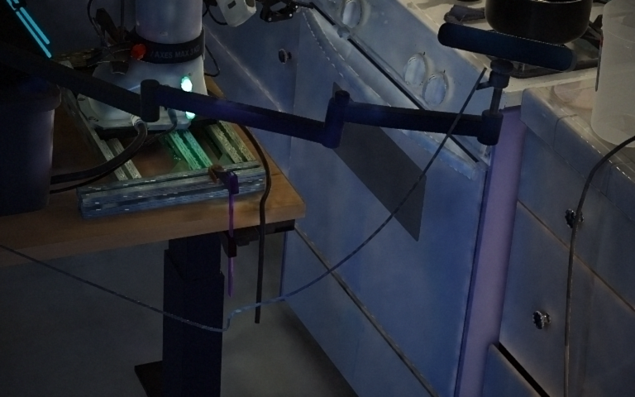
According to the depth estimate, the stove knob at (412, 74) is 3.05 m from the camera.
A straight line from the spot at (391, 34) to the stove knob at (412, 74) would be 0.13 m long.
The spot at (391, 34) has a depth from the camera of 3.14 m.
